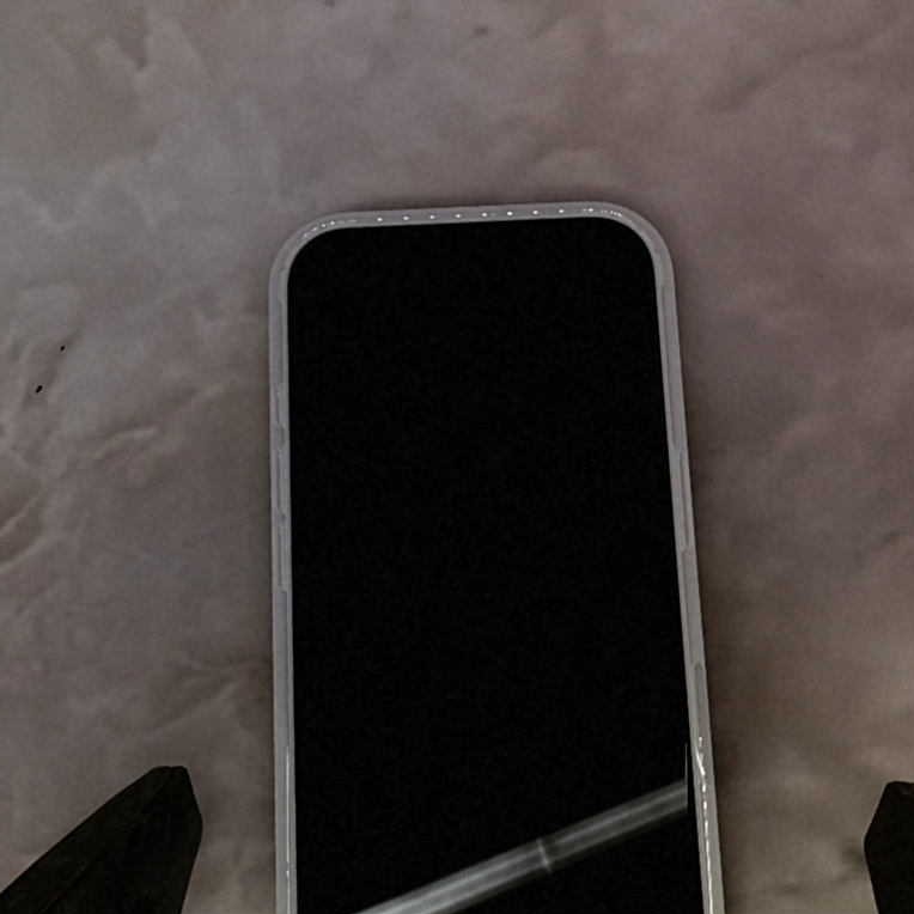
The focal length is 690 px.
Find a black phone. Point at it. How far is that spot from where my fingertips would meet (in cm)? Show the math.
Where the fingertips would meet: at (527, 813), depth ≈ 9.6 cm
Black phone: at (415, 556), depth ≈ 12.4 cm
Forward = object depth - fingertip depth = 12.4 - 9.6 = 2.8 cm
Right of the fingertips ≈ -1.8 cm
Down from the fingertips ≈ -3.2 cm
Straight-line distance = sqrt(forward^2 + right^2 + down^2) = sqrt(2.8^2 + (-1.8)^2 + (-3.2)^2) = 4.6 cm
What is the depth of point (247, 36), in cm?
14.9
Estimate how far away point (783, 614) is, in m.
0.134
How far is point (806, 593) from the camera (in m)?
0.135
